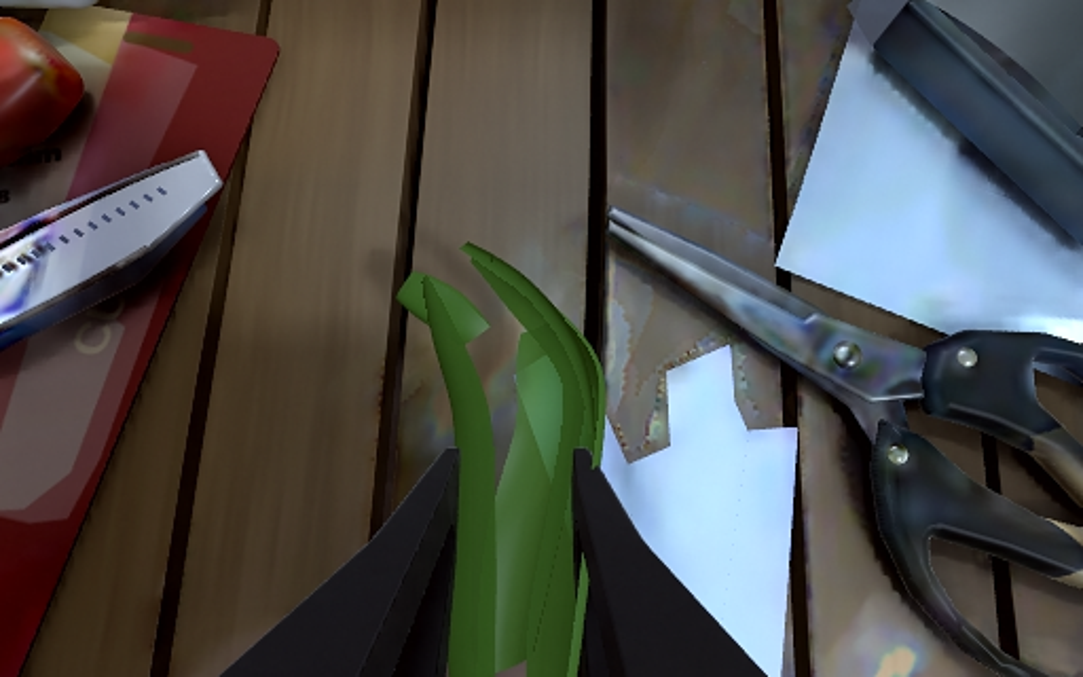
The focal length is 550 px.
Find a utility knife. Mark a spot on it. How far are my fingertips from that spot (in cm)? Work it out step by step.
Where the fingertips would meet: pixel (517, 468), depth ~ 11.7 cm
Utility knife: pixel (43, 273), depth ~ 13.9 cm
Forward = object depth - fingertip depth = 13.9 - 11.7 = 2.2 cm
Right of the fingertips ~ -12.0 cm
Down from the fingertips ~ -4.4 cm
Straight-line distance = sqrt(forward**2 + right**2 + down**2) = sqrt(2.2**2 + (-12.0)**2 + (-4.4)**2) = 13.0 cm
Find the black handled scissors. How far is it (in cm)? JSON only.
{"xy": [948, 369], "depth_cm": 13.9}
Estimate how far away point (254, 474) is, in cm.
14.3
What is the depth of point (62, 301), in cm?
13.8
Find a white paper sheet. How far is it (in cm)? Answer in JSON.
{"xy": [990, 263], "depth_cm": 15.4}
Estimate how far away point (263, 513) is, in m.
0.142
